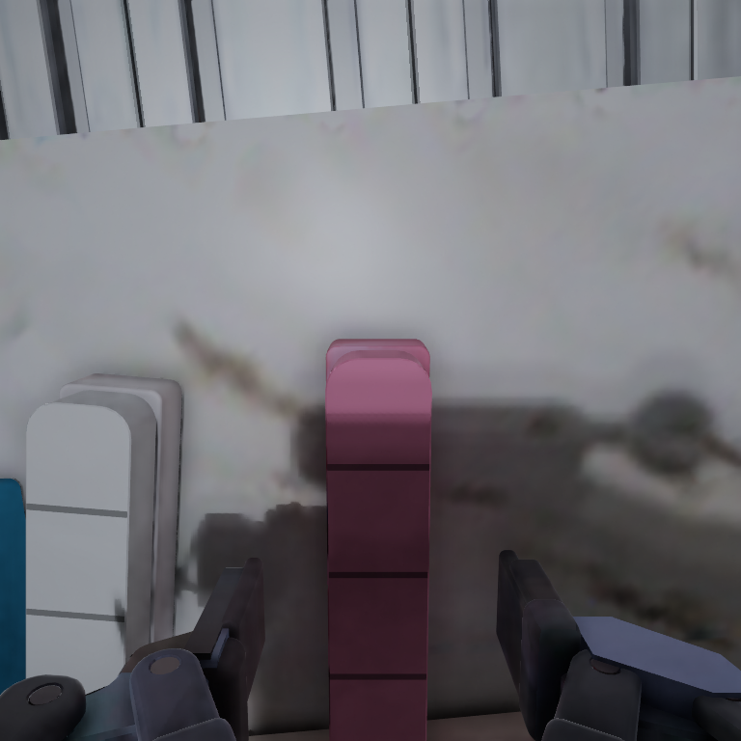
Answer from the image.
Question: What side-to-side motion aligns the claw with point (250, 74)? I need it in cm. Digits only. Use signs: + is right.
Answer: -4

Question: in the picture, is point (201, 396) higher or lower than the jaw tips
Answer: higher

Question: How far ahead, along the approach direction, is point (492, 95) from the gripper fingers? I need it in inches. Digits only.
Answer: 3

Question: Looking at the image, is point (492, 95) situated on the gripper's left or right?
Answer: right

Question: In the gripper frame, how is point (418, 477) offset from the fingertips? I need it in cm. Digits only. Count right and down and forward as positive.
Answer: 1, -3, 1

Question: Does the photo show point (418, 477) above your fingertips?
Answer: yes

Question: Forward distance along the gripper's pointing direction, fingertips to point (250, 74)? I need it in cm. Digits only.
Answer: 6

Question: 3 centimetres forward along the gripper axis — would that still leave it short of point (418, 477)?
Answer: no

